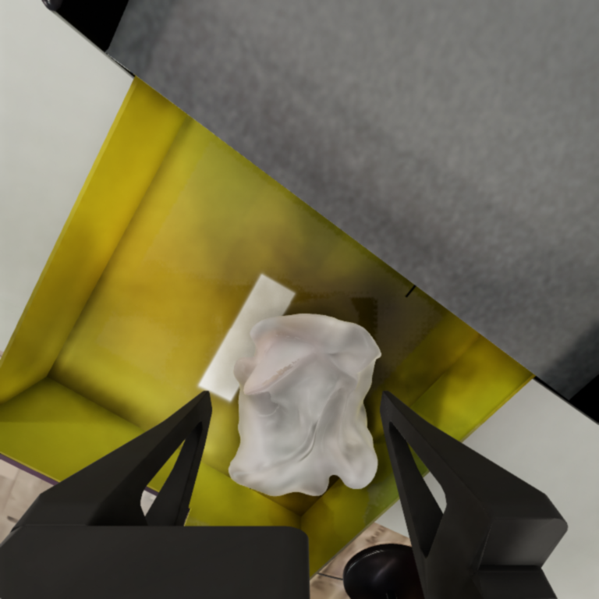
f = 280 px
To point straight at the spot at pixel column 70, row 274, the robot's hand shifts in its camera picture up.
The spot at pixel column 189, row 366 sits 0.065 meters from the gripper's fingertips.
The remaining forward travel before the fingers are even with the spot at pixel column 70, row 274 is 0.006 meters.
From the fingertips, the distance to the spot at pixel column 228, row 221 comes to 0.097 meters.
With respect to the fingers, the spot at pixel column 70, row 274 is located on the left.
